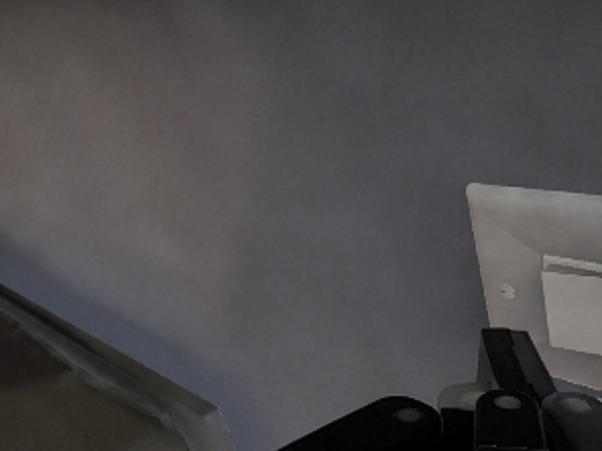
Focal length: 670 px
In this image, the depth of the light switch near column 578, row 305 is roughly 0.196m.
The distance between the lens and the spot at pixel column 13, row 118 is 0.490m.
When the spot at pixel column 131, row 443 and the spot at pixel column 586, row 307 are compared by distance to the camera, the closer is the spot at pixel column 586, row 307.
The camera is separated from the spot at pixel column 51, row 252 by 0.592m.
